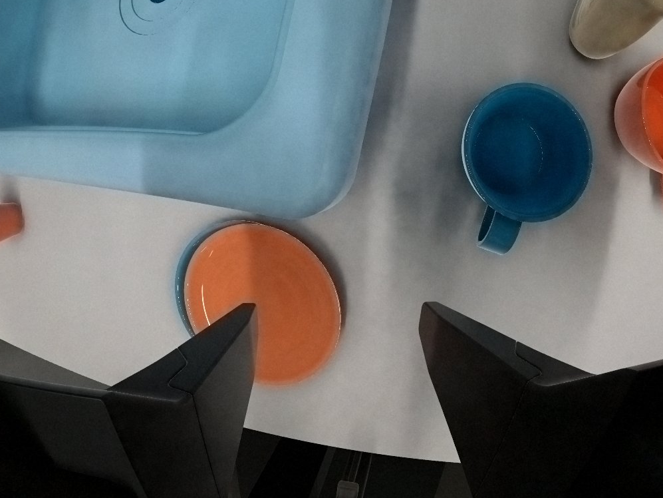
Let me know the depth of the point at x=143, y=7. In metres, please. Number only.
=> 0.162
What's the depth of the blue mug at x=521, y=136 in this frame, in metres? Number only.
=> 0.170
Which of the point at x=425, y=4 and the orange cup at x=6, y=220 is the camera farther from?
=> orange cup at x=6, y=220
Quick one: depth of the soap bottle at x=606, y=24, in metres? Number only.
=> 0.115
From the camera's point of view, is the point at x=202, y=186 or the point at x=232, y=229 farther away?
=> point at x=232, y=229
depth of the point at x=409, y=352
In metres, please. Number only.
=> 0.213
